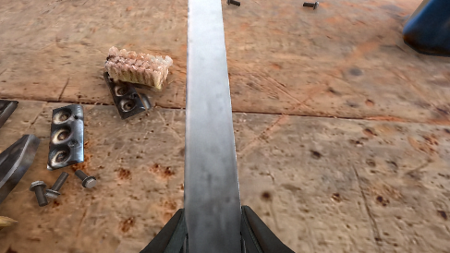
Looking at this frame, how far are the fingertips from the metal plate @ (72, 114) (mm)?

231 mm

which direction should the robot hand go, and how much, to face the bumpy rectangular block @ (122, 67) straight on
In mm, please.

111 mm to the left, then 69 mm up

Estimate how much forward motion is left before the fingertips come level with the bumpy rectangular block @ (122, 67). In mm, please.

182 mm

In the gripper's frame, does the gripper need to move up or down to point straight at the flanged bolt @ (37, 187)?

down

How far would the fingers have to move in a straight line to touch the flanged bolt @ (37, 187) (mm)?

197 mm

